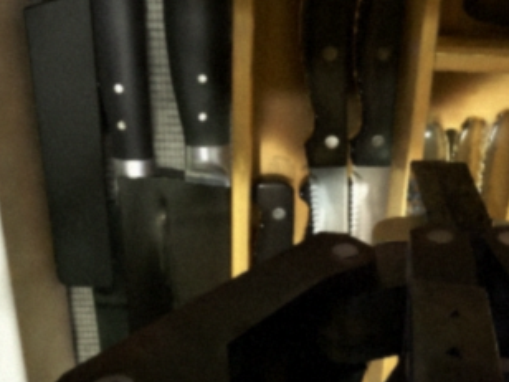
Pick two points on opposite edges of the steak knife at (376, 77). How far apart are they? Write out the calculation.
Actual size ≈ 1.8 cm
Edge pixels: (355, 77), (398, 79)
Apparent size = sqrt((398 - 355)^2 + (79 - 77)^2) = 43 px
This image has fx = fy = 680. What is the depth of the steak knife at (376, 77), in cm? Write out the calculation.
Distance = focal length * actual size / apparent size = 680 * 1.8 / 43 = 28.5 cm
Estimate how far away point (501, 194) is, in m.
0.314
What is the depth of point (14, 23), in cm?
26.7
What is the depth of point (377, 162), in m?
0.303
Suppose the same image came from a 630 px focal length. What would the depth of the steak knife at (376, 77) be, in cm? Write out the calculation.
Distance = focal length * actual size / apparent size = 630 * 1.8 / 43 = 26.4 cm
